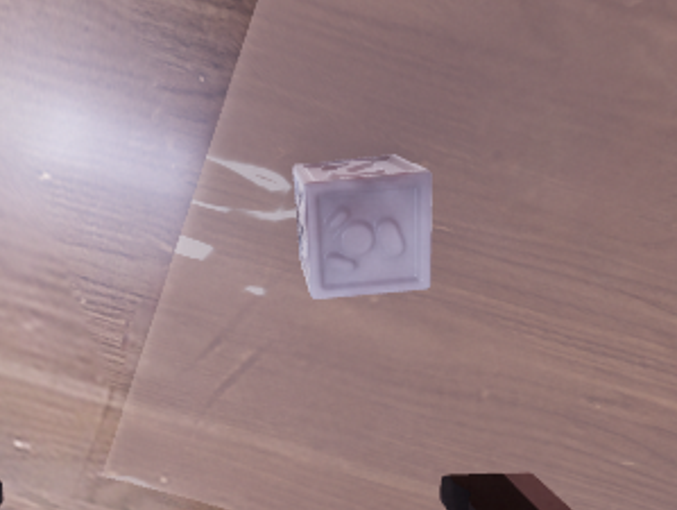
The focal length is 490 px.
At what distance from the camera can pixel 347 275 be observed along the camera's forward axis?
216 millimetres

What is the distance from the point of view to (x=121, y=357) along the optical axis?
26.5cm

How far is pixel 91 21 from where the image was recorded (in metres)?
0.21

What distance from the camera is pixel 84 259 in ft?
0.80

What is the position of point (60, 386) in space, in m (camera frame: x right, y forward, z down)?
(-0.170, 0.263, 0.078)

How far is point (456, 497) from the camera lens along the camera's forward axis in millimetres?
87

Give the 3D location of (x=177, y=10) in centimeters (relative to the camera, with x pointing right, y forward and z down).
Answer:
(-7.9, 21.4, -11.5)

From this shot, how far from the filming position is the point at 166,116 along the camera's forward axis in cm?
22.8

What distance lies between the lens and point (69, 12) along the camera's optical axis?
204 millimetres

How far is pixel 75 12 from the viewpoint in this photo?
20.4 cm
